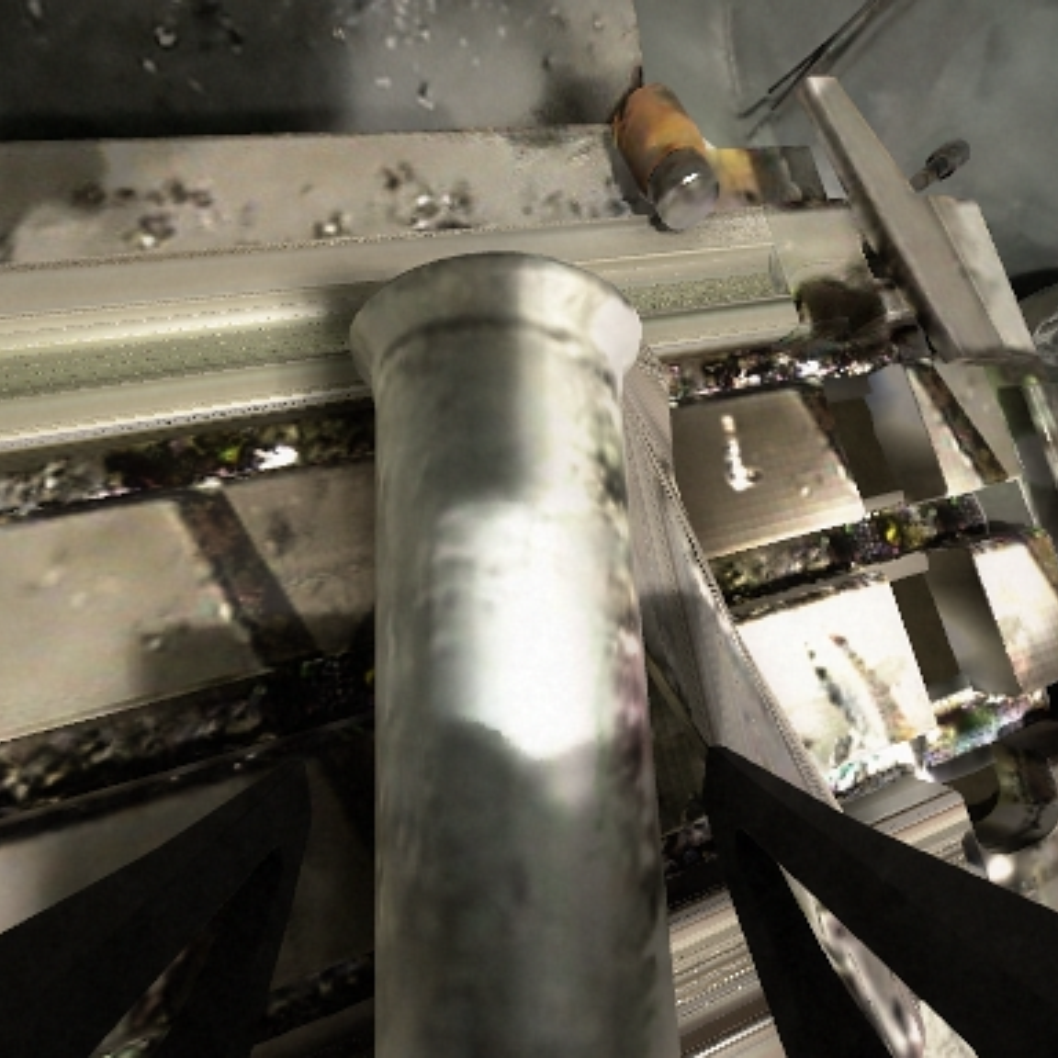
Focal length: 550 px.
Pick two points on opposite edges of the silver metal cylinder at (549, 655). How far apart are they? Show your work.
Actual size ≈ 4.5 cm
Edge pixels: (375, 661), (644, 652)
Apparent size = √((644 − 375)² + (661 − 652)²) = 269 px
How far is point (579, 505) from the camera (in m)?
0.089
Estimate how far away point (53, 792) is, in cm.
12.0
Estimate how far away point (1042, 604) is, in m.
0.170
